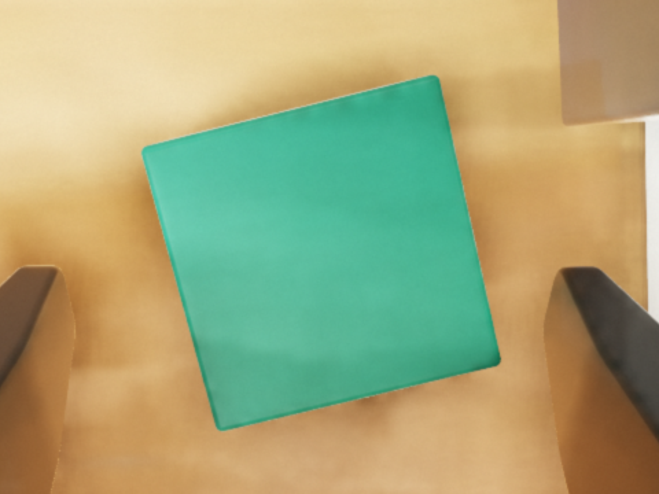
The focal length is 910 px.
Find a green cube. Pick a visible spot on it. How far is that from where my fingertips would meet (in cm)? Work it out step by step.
Where the fingertips would meet: at (308, 300), depth ≈ 10.0 cm
Green cube: at (326, 298), depth ≈ 8.9 cm
Ahead = object depth - fingertip depth = 8.9 - 10.0 = -1.1 cm
Right of the fingertips ≈ 0.2 cm
Down from the fingertips ≈ -0.1 cm
Straight-line distance = sqrt(ahead^2 + right^2 + down^2) = sqrt((-1.1)^2 + 0.2^2 + (-0.1)^2) = 1.1 cm
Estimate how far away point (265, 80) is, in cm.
11.5
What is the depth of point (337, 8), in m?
0.11
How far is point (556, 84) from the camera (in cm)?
11.5
